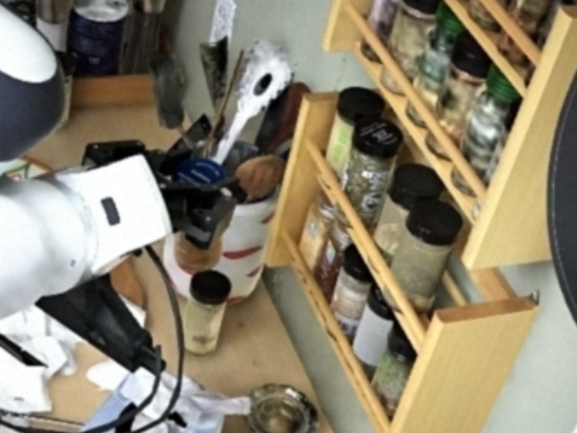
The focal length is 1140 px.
2000 millimetres — is the wall spice rack located at (479, 345) closer than that to the camera? Yes or no? -> yes
How far does the camera sit from pixel (318, 329)? -> Maybe 1407 millimetres.
Can you estimate how far pixel (201, 230) is from the wall spice rack located at (479, 345)? -> Just about 260 millimetres.
Determine the distance from pixel (318, 329) to pixel (221, 220). -> It comes to 505 millimetres.
depth check: pixel (314, 71) vs pixel (403, 205), which is farther -> Pixel (314, 71) is further away.
What's the depth to pixel (224, 324)? -> Roughly 1472 millimetres.
Depth reading at pixel (218, 312)? -> 1376 millimetres, roughly.
